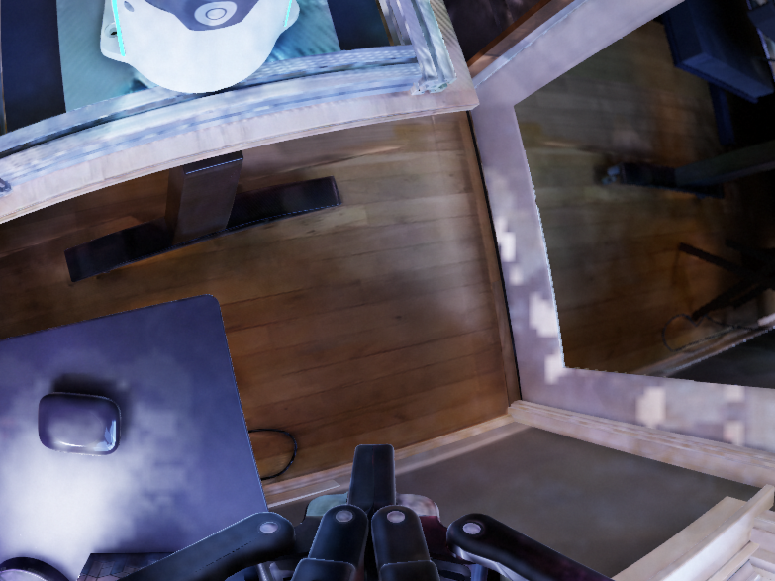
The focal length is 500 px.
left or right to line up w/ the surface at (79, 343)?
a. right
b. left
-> b
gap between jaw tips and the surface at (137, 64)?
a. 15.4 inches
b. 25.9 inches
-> a
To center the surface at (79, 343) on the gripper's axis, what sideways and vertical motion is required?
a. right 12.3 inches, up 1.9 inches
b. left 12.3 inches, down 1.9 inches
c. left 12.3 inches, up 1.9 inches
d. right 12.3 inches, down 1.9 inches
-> b
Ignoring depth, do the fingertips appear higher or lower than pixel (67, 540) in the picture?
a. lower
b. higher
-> b
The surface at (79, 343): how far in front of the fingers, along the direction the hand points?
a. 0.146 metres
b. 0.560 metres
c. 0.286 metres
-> c
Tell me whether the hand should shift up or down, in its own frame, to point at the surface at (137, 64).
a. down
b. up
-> b
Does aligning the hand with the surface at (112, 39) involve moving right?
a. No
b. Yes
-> a
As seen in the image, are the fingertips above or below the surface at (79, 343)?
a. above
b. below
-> b
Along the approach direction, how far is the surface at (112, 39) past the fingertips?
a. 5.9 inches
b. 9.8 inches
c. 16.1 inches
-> b
